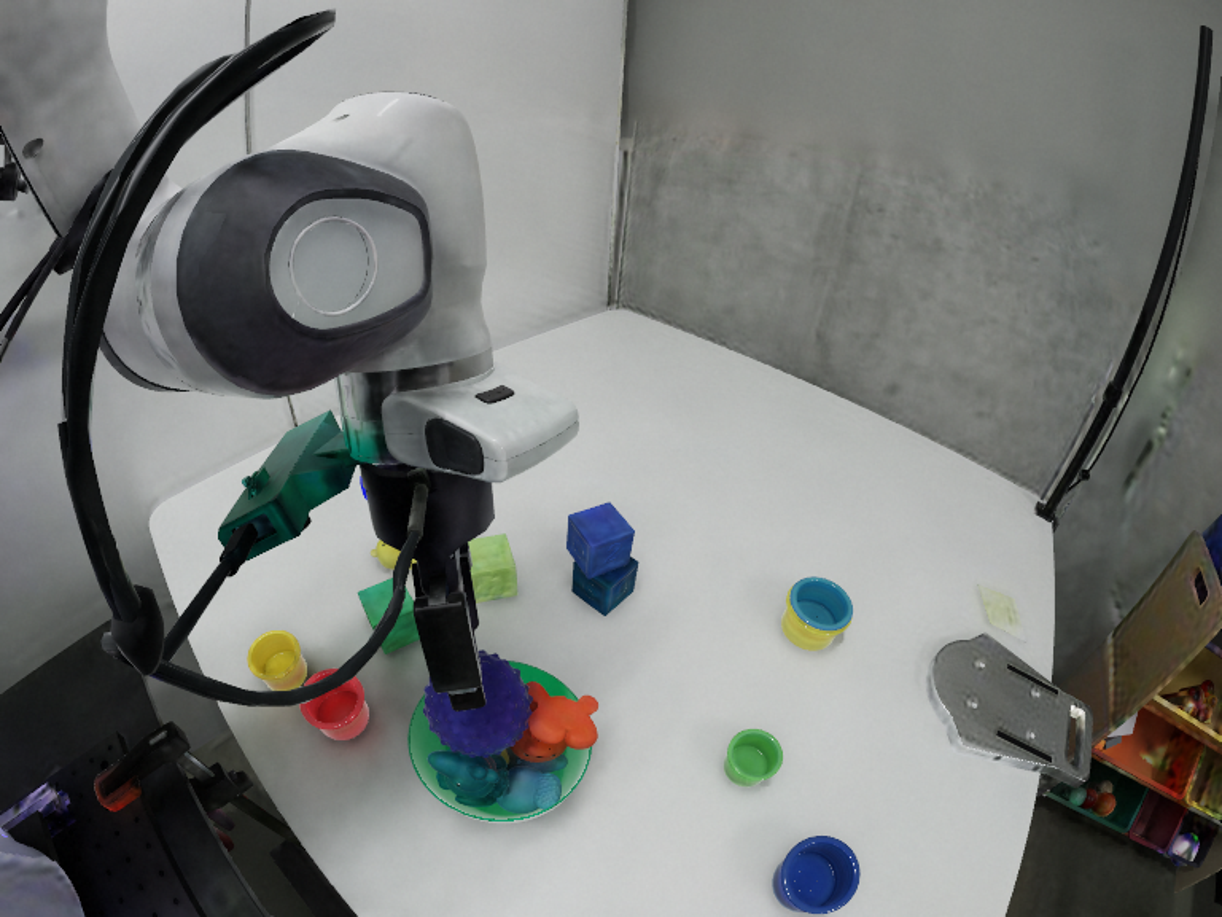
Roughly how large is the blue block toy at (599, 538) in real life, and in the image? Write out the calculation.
True size ≈ 7.3 cm
Opposite edges: (588, 507), (611, 569)
Apparent size = √((611 − 588)² + (569 − 507)²) = 66 px
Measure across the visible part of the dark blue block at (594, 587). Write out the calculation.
True size ≈ 7.5 cm
Opposite edges: (571, 589), (634, 584)
Apparent size = √((634 − 571)² + (589 − 584)²) = 63 px
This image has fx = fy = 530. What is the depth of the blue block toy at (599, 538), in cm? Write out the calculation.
Depth = focal length × true size ÷ apparent size = 530 × 7.3 ÷ 66 = 58.6 cm
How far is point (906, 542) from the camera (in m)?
0.732
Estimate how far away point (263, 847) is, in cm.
69.6
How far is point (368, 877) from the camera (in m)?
0.318
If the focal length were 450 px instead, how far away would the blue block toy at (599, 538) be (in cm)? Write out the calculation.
Depth = focal length × true size ÷ apparent size = 450 × 7.3 ÷ 66 = 49.8 cm
